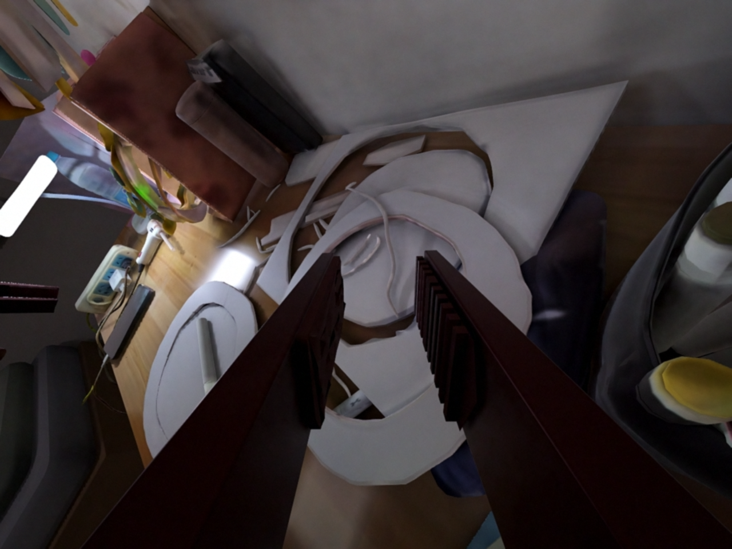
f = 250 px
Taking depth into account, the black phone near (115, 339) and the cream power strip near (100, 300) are 7 inches apart.
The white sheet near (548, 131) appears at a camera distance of 8 inches.
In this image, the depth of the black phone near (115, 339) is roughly 22 inches.
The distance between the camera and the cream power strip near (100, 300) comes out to 26 inches.
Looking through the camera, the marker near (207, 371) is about 14 inches away.
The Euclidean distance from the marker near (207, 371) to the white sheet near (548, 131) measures 18 inches.
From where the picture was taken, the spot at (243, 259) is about 17 inches away.
